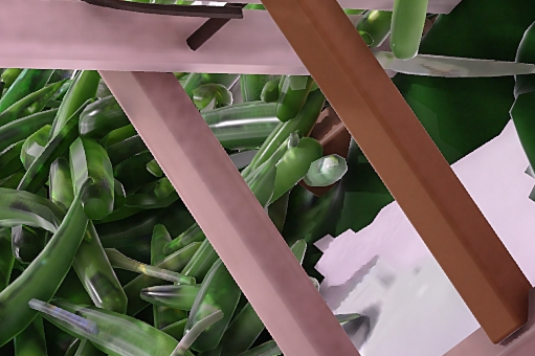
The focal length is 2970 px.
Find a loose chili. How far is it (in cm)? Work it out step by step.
Position in the image: (201, 94)
Edge pixels: (193, 99), (230, 91)
Apparent size = √((230 − 193)² + (99 − 91)²) = 38 px
Actual size ≈ 2.4 cm
Depth = focal length × actual size ÷ apparent size = 2970 × 2.4 ÷ 38 = 187.6 cm
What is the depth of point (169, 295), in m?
1.708
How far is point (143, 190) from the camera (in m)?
1.866
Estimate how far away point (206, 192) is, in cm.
148.6
